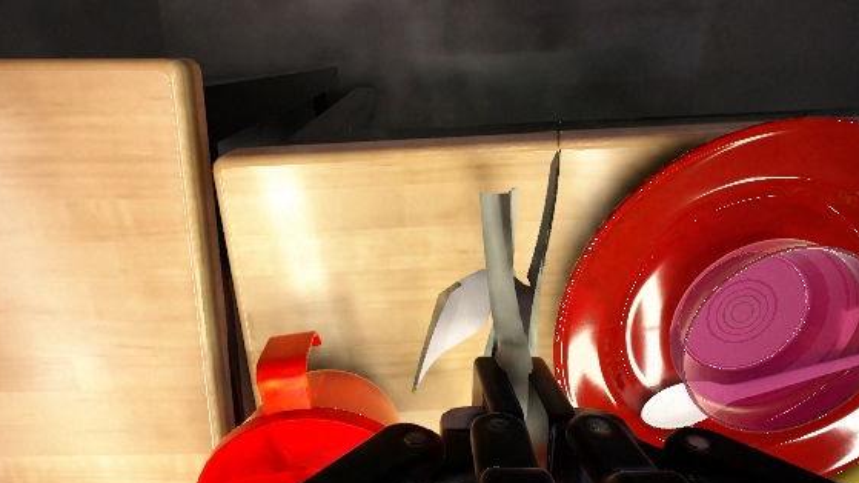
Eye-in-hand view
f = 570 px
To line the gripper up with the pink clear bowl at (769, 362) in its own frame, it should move 211 millimetres right and 76 millimetres down.
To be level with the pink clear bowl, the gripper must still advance 190 millimetres.
